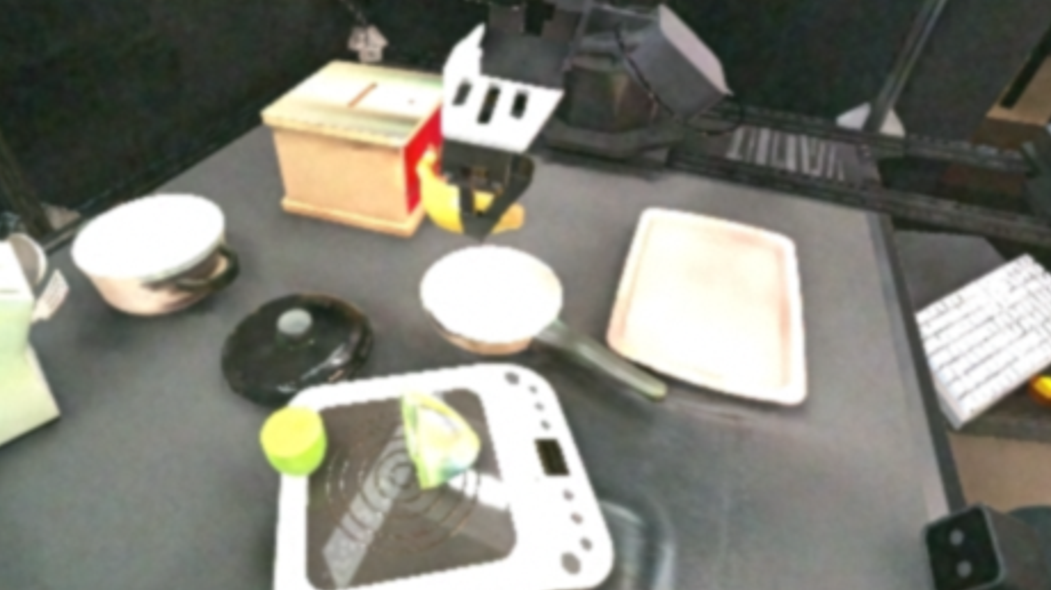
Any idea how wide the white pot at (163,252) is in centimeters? Roughly 11.3 cm
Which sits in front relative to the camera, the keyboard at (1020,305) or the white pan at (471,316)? The white pan
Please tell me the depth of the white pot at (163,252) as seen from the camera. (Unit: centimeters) Roughly 53.7 cm
